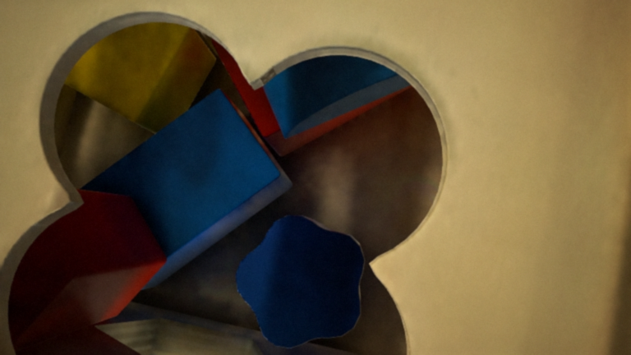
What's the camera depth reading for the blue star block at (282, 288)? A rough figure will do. Roughly 13 centimeters
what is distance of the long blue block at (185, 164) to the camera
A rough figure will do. Roughly 15 centimeters
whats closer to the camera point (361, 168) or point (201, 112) Point (201, 112)
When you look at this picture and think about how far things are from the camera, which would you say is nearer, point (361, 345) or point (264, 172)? Point (264, 172)
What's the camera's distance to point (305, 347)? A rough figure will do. Roughly 16 centimeters
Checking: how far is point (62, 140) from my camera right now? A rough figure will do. Roughly 18 centimeters
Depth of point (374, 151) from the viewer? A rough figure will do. Roughly 17 centimeters
